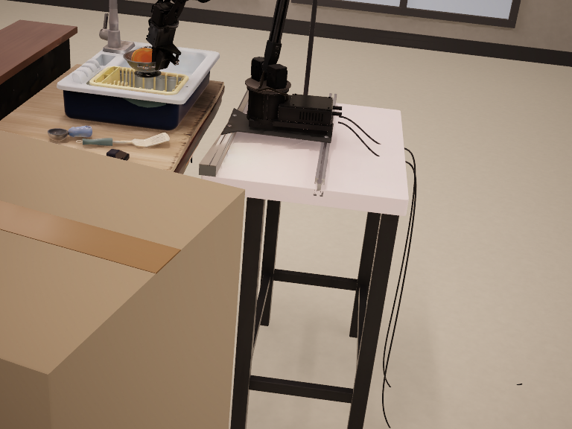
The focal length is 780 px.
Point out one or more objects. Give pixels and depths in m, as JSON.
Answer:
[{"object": "spatula", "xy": [143, 142], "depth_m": 1.581}, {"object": "metal strainer", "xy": [134, 64], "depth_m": 1.629}, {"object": "blue handled scoop", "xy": [73, 131], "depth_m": 1.560}, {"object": "yellow dish rack", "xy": [104, 77], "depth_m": 1.680}]

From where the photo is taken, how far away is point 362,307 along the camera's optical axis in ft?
7.06

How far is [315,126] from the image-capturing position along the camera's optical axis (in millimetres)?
1752

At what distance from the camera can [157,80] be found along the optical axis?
1.73 m

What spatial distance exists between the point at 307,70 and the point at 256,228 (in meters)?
0.51

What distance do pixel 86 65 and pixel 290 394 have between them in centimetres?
87.8

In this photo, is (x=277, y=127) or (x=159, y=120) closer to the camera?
(x=159, y=120)

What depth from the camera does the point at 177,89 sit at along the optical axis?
5.350 feet

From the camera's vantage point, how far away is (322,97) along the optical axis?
1.80m

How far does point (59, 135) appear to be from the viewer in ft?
5.05

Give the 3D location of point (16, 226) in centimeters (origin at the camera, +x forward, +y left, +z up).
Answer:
(74.0, 25.6, -1.2)

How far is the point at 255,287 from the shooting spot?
1.71 metres

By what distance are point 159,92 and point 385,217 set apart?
53.0cm

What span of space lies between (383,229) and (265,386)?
0.50m

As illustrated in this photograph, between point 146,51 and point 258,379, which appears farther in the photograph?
point 258,379

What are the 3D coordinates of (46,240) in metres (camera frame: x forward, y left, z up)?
(0.723, 0.221, -0.024)

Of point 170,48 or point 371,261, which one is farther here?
point 371,261

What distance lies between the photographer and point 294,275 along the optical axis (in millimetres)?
2278
